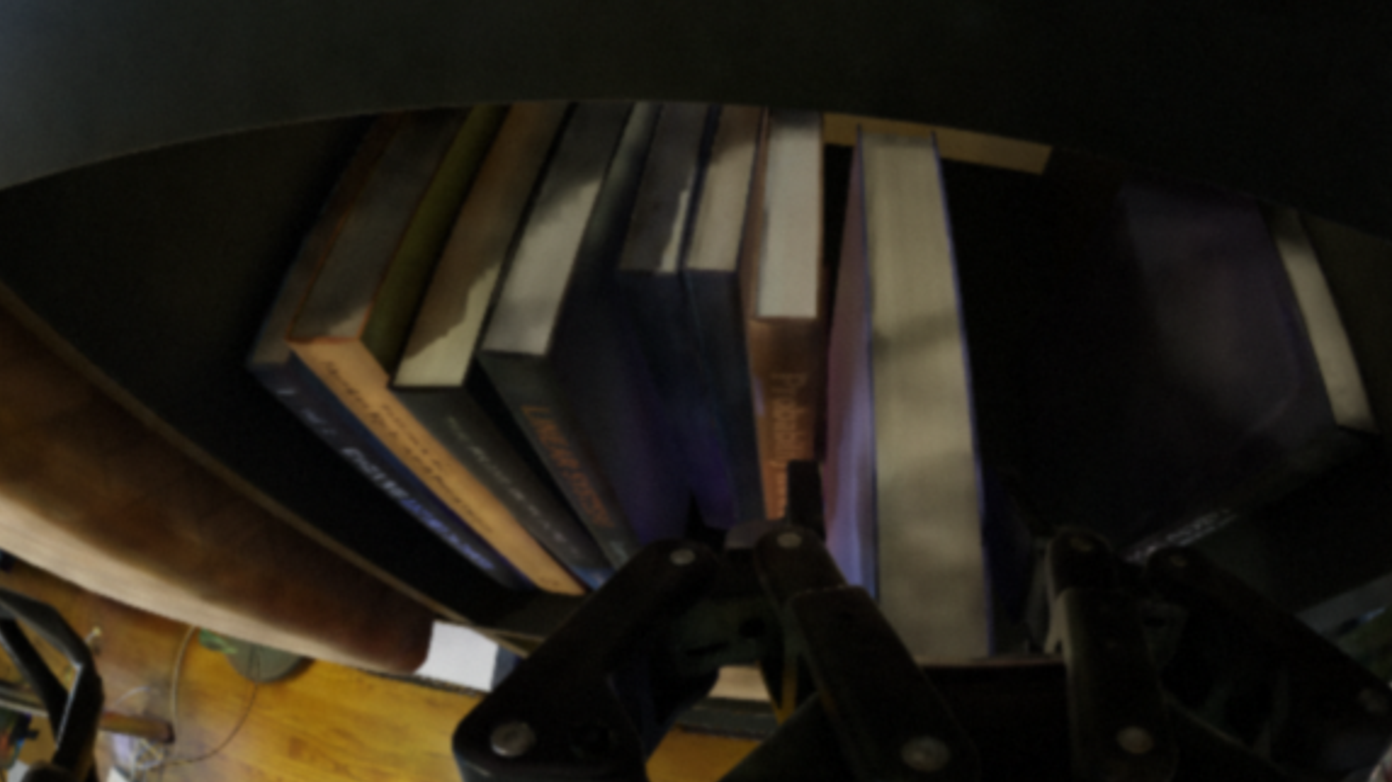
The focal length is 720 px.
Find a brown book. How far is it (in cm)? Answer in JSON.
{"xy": [798, 156], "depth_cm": 19.3}
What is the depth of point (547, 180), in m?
0.188
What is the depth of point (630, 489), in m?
0.256
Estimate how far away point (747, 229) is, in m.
0.201
